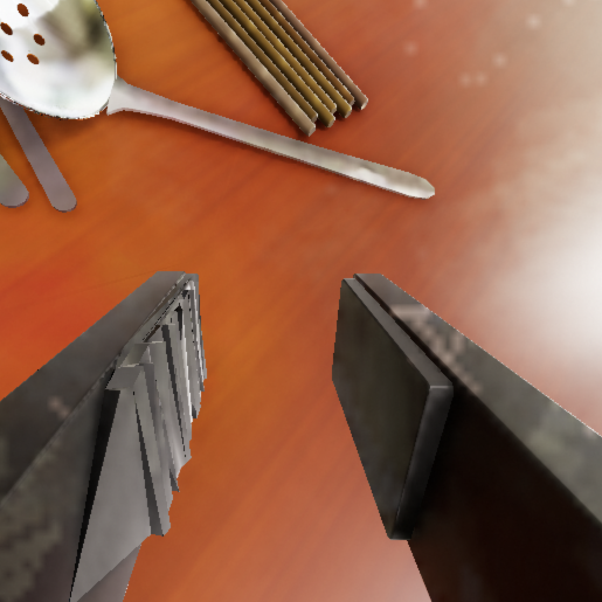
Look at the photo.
Determine, in the wrist camera frame, whether the TCP must shift up or down to point straight at the silver perforated steel ladle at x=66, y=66. up
With depth held fixed, what translation aligns the gripper with the surface at x=28, y=156 in centimeters? 9.2 to the left, 4.2 up
Which of these is nearer to the robot's fingertips: the long steel spoon at x=63, y=195 or the surface at x=506, y=361? long steel spoon at x=63, y=195
What vertical correction in the tool frame aligns the tool tip with the surface at x=483, y=98 in centimeters? 8.0 up
Need the left-right offset of the silver perforated steel ladle wrt the fingertips. In centimeters, please. 8.4 to the left
Should the TCP slide left or right to align with the surface at x=483, y=98? right
Along the approach axis, how far is the silver perforated steel ladle ahead of the jaws in centimeters? 10.8
